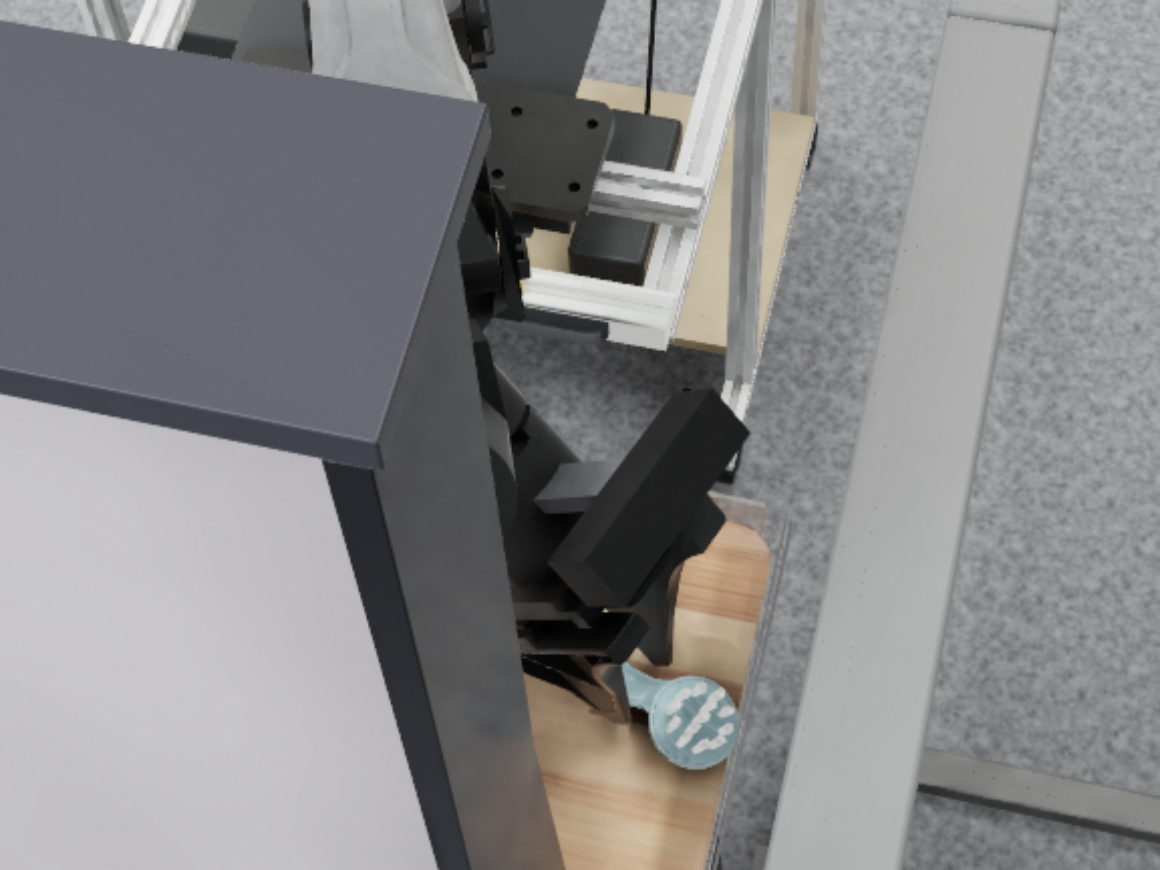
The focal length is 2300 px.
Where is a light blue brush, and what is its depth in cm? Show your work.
Pixel: (703, 707)
Edges: (668, 760), (684, 677)
Size in the image = sqrt((684 - 668)^2 + (760 - 677)^2) = 85 px
True size ≈ 3.8 cm
Depth = focal length * true size / size in the image = 2300 * 3.8 / 85 = 102.8 cm
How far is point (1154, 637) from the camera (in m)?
1.684
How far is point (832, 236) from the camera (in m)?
1.870
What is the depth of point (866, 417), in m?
0.834
